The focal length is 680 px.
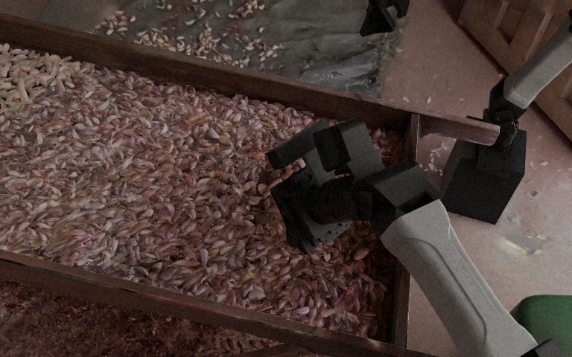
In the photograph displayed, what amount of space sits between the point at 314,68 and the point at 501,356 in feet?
4.225

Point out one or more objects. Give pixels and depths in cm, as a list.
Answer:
- brown wooden tray (290, 91): 127.8 cm

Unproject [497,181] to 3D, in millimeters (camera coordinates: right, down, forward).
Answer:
(472, 7, 1509)

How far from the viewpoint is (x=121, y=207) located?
112.7cm

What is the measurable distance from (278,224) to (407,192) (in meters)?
0.431

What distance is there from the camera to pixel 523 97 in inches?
54.23

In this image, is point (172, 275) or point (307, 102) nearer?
point (172, 275)

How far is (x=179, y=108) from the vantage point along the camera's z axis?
1264 mm

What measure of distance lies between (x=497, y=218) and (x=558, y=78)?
454 mm

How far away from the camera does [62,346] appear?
127.1 cm

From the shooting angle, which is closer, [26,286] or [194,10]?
[26,286]

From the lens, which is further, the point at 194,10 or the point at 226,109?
the point at 194,10

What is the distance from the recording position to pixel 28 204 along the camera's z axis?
1085 millimetres

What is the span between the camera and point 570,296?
1191mm

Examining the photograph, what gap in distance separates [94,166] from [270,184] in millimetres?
304

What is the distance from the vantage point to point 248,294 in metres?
1.030

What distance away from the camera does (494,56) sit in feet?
6.505

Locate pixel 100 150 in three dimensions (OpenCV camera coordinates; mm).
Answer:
(-328, -49, 1196)
